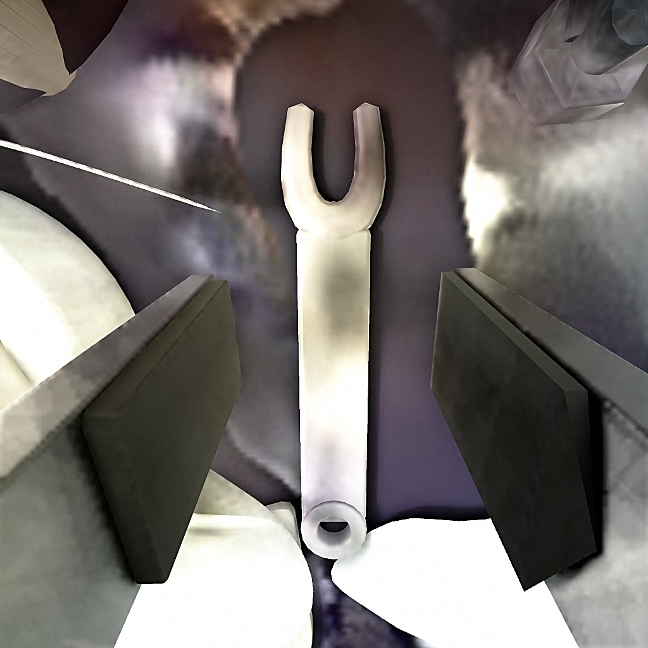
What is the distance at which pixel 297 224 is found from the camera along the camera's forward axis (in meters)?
0.098

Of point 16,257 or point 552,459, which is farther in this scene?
point 16,257

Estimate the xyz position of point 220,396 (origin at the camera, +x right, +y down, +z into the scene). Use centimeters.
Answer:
(-1.7, 1.2, 6.3)

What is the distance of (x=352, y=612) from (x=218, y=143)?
152 millimetres

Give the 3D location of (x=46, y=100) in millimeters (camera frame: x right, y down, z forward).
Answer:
(-72, -58, 98)

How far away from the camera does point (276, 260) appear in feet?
0.344

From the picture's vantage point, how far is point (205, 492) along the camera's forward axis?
0.314 feet

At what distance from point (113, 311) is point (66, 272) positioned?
0.014m

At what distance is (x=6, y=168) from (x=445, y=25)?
120mm

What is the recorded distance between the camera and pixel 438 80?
0.314ft

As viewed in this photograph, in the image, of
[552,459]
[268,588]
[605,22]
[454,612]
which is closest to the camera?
[552,459]

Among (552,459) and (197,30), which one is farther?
(197,30)

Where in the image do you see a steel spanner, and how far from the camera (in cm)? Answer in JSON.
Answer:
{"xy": [325, 438], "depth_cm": 10.9}

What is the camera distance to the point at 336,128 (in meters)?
0.098

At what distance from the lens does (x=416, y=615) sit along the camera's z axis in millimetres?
116

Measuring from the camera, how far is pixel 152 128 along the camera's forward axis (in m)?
0.099

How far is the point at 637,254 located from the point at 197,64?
127 millimetres

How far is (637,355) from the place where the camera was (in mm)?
109
